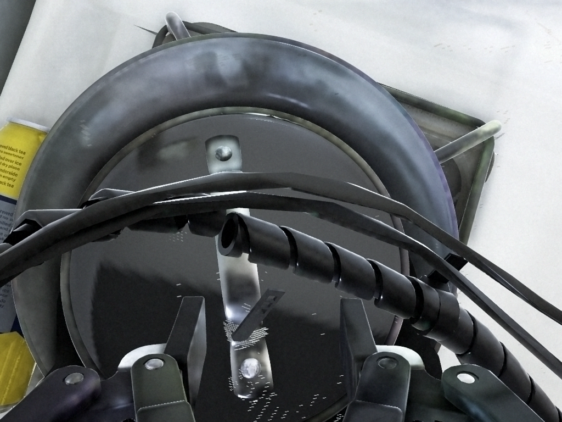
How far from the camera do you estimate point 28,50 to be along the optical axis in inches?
13.20

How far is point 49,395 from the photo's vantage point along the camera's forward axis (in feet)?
0.443

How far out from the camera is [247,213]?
0.788 feet

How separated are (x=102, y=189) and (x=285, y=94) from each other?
193 mm

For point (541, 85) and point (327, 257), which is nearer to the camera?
point (327, 257)

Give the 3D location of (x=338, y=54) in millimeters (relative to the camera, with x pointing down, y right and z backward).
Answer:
(-98, 36, -360)

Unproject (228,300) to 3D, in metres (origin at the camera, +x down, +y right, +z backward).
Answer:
(0.036, -0.021, -0.232)

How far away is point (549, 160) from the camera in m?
0.364

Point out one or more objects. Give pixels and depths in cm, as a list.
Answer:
- burner grate (459, 146): 32.3 cm

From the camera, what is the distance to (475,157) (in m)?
0.362

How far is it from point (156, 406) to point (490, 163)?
29.4 centimetres

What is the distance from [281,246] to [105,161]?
7.47 inches

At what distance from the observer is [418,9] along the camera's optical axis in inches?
13.97

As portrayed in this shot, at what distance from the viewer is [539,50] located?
1.173ft

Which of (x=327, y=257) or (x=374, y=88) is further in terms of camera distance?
(x=374, y=88)

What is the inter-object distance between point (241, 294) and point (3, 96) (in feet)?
0.671

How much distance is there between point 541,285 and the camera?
35.8 centimetres

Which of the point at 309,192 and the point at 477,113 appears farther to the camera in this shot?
the point at 477,113
